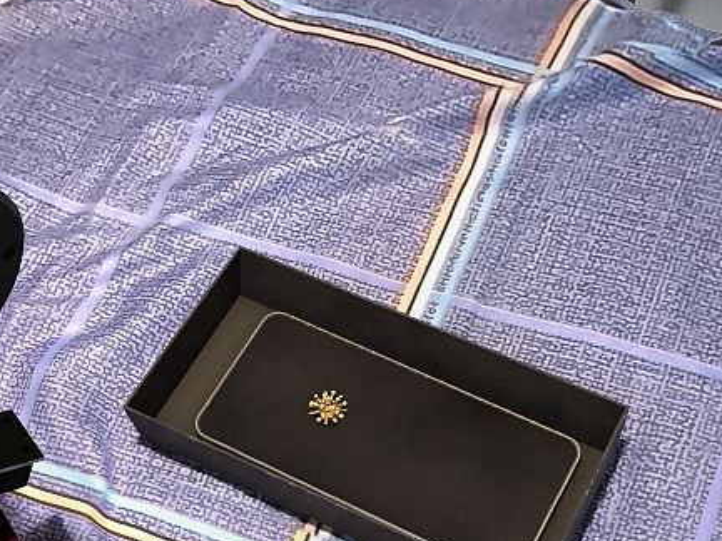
More than 200 centimetres between the camera and the surface at (505, 491)?
Answer:
no
What's the camera's distance to the surface at (299, 349), in cm?
Answer:
75.1 centimetres
Range to the surface at (676, 162), in cm?
Answer:
81.3 centimetres
How far back from the lens is the surface at (547, 35), in cm?
Answer:
87.4 centimetres
Could you estimate how far the surface at (699, 293) is from the camera, in cm?
Answer:
77.3 centimetres
Could you estimate how far the surface at (433, 224) is from the camera, in cm?
Answer:
80.6 centimetres
At what distance from the camera does the surface at (361, 301) appear, in cm?
Answer:
73.7 centimetres
How distant is the surface at (299, 349) from the surface at (361, 301), in cm?
Answer:
4.0 centimetres
